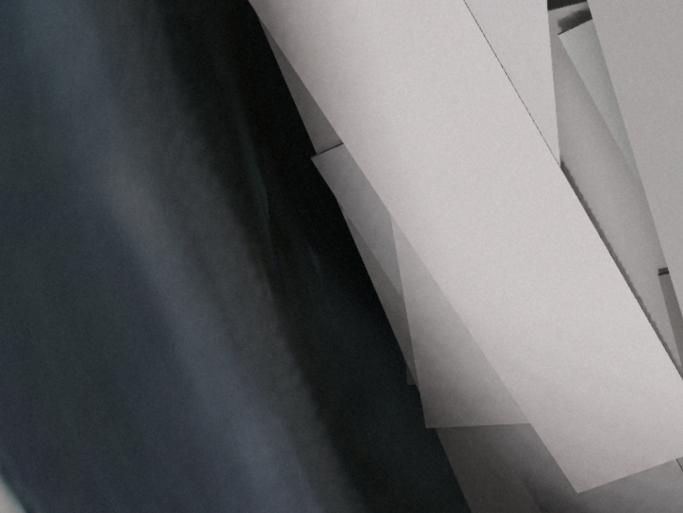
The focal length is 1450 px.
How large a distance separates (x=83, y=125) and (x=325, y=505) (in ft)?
0.384

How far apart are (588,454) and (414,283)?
2.42 inches

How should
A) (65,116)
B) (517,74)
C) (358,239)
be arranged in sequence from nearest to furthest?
(65,116)
(517,74)
(358,239)

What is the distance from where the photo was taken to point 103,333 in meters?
0.198

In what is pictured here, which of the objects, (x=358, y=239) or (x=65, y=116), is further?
(x=358, y=239)

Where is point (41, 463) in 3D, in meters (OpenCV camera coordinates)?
(-0.033, 0.023, 0.164)

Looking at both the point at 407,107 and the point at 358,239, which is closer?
the point at 407,107

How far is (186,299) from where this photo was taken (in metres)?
0.245

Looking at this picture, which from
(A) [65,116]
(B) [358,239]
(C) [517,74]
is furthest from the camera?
(B) [358,239]

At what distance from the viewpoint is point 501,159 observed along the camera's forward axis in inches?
11.46

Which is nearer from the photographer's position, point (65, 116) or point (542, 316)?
point (65, 116)

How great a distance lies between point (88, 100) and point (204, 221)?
64 millimetres

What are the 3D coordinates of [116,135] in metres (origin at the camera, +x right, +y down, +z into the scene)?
(-0.035, -0.019, 0.230)

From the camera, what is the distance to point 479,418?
331 millimetres

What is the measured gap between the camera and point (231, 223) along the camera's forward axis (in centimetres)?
29.9

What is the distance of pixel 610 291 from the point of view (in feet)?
1.005

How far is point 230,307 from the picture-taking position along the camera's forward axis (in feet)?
0.896

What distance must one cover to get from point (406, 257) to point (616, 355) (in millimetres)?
52

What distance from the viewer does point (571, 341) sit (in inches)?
12.40

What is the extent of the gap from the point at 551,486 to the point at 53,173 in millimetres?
186

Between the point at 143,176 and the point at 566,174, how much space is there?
9.5cm

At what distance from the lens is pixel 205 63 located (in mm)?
325

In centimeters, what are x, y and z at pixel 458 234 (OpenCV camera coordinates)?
(2.4, -0.5, 30.2)
